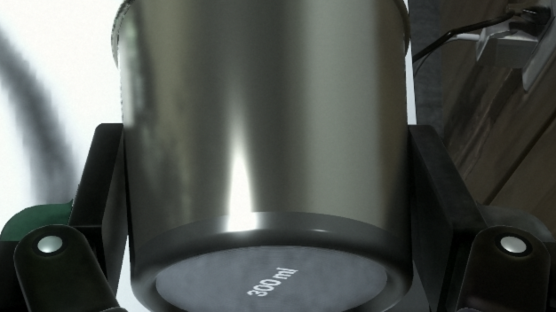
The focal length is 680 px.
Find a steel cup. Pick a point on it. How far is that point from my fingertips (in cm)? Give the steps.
Where the fingertips would meet: at (262, 145), depth ≈ 16.0 cm
Steel cup: at (306, 141), depth ≈ 12.0 cm
Forward = object depth - fingertip depth = 12.0 - 16.0 = -4.0 cm
Right of the fingertips ≈ 0.5 cm
Down from the fingertips ≈ -0.2 cm
Straight-line distance = √(forward² + right² + down²) = √((-4.0)² + 0.5² + (-0.2)²) = 4.0 cm
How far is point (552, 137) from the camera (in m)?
0.693
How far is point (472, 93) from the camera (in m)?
1.015
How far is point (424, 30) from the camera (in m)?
1.285
